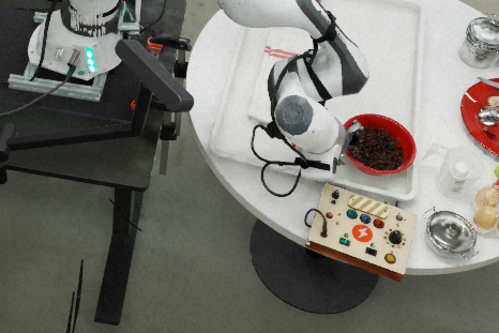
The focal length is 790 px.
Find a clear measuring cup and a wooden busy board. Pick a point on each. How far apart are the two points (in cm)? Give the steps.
Clear measuring cup: pixel (477, 170), depth ≈ 167.9 cm
Wooden busy board: pixel (379, 231), depth ≈ 159.8 cm
Difference in the image plane ≈ 25.5 cm
Depth difference = 167.9 − 159.8 = 8.1 cm
Distance = √(difference in the image plane² + depth difference²) = √(25.5² + 8.1²) = 26.8 cm
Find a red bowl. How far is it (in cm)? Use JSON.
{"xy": [389, 125], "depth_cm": 176.2}
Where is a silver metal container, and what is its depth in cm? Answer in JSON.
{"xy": [478, 57], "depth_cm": 193.5}
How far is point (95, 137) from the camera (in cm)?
138.9
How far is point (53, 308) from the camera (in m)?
2.26
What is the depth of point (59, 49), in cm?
178.5
